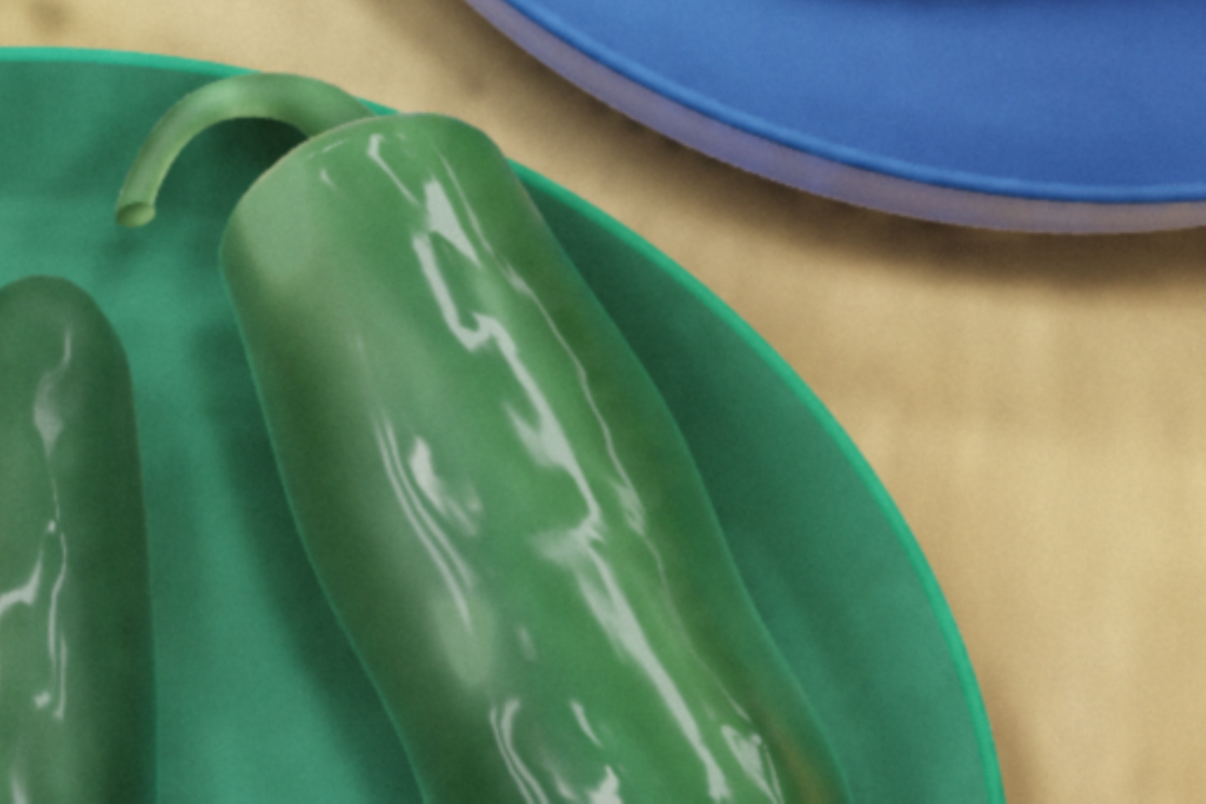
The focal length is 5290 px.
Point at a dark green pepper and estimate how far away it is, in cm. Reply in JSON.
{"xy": [391, 360], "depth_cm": 52.3}
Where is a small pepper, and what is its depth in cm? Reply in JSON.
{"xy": [15, 689], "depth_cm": 49.9}
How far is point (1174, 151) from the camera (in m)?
0.594
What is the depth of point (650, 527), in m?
0.519
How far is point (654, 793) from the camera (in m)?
0.498
